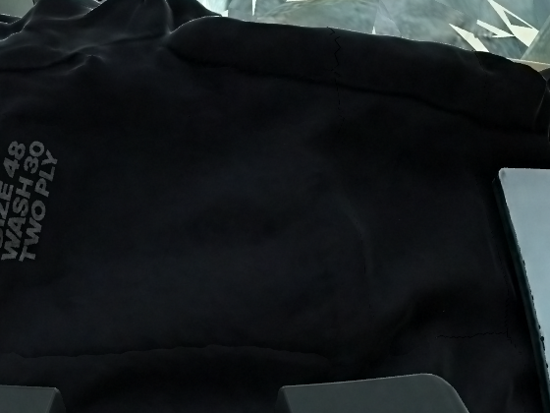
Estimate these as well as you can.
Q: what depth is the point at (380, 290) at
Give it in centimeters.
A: 20.2 cm
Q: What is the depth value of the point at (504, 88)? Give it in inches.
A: 9.5 in
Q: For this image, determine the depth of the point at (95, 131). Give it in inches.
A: 8.2 in
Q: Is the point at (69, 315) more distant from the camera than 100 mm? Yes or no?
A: yes
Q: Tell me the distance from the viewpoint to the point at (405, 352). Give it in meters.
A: 0.205 m
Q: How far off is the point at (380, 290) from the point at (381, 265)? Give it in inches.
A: 0.5 in
